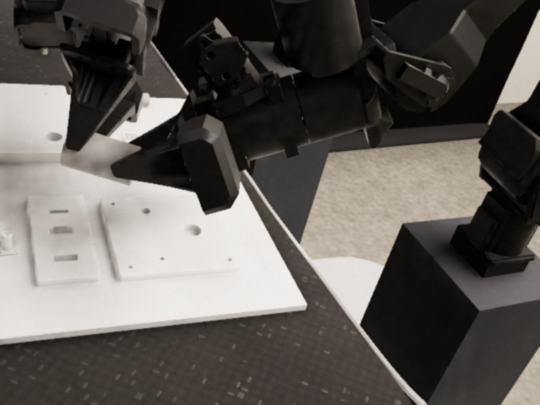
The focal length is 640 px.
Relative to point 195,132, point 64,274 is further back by 9.7 centimeters.
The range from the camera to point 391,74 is 46.3 centimeters.
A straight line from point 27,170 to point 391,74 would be 37.9 centimeters long.
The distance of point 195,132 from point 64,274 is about 18.5 centimeters.
